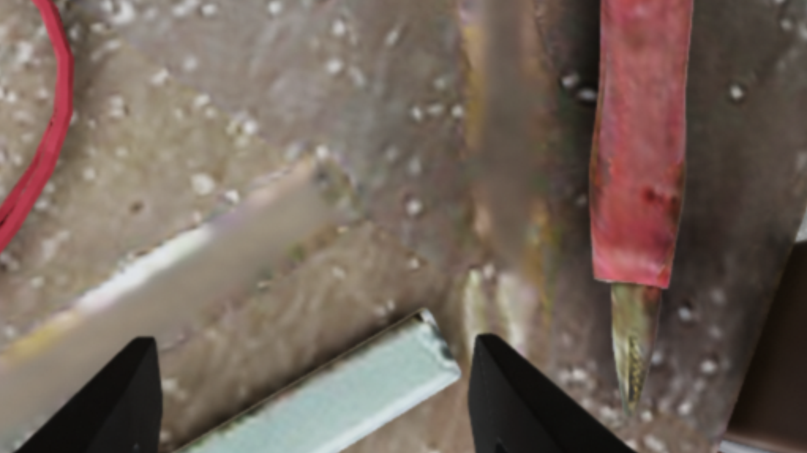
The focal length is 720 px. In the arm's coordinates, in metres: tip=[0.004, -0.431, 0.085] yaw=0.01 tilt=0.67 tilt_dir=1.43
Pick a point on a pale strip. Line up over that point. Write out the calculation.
Pale strip: at (341, 387)
Spot straight below the gripper: (284, 338)
Gap right in the picture: about 0.012 m
Gap up in the picture: about -0.009 m
Picture right, in the arm's axes = (cos(yaw), sin(yaw)) = (cos(0.01), sin(0.01)) = (1.000, 0.010)
Picture up, in the arm's axes = (-sin(yaw), cos(yaw)) = (-0.010, 1.000)
Move = gap right * picture right + gap up * picture up = 0.012 * (1.000, 0.010) + (-0.009) * (-0.010, 1.000) = (0.012, -0.009) m
New position = tip + move = (0.004, -0.431) + (0.012, -0.009) = (0.016, -0.440) m
Length of the move = sqrt(0.012^2 + (-0.009)^2) = 0.015 m
Already lined up (within 0.02 m)? 0.015 < 0.02, so yes
